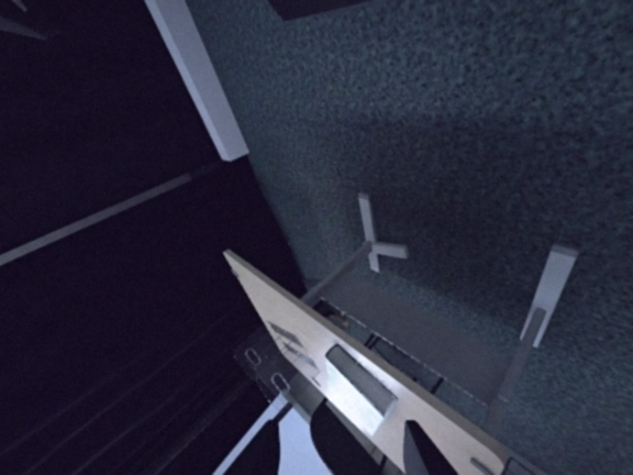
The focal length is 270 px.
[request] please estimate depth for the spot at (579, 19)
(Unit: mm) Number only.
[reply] 472
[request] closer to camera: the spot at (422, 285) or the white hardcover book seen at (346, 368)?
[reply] white hardcover book seen at (346, 368)
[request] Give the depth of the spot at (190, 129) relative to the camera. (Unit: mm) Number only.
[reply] 1707
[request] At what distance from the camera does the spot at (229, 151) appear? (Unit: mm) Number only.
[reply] 1747
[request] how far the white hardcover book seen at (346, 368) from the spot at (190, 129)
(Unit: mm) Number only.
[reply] 1686
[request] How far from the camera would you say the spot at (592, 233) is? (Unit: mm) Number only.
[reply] 632
